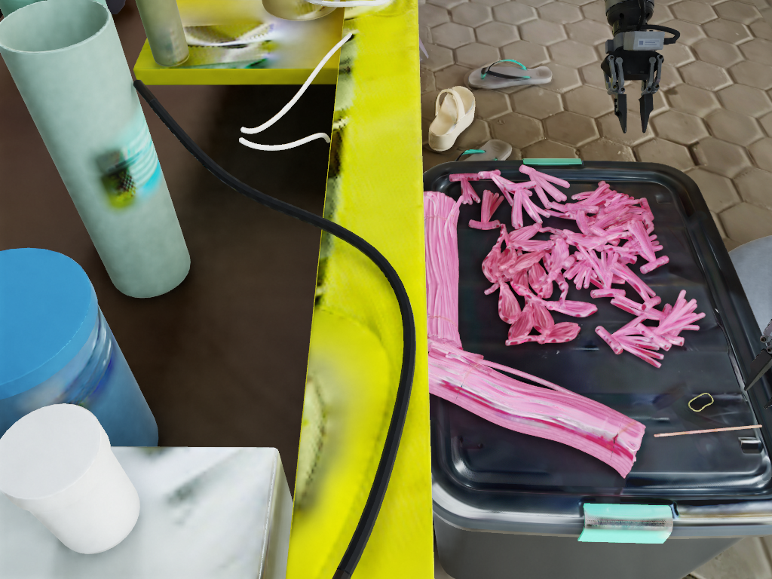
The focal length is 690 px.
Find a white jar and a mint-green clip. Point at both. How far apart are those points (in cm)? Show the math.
White jar: pixel (37, 454), depth ≈ 30.7 cm
Mint-green clip: pixel (643, 517), depth ≈ 82.4 cm
Offset across the image ≈ 50.5 cm
Depth offset = 82.4 - 30.7 = 51.7 cm
Total distance = √(offset across the image² + depth offset²) = √(50.5² + 51.7²) = 72.3 cm
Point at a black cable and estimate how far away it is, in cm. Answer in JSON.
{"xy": [351, 550], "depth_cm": 33.6}
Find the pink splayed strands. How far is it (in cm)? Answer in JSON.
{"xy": [467, 187], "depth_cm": 121.0}
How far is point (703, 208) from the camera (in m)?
1.177
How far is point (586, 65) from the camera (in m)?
2.180
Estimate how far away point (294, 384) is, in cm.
60.6
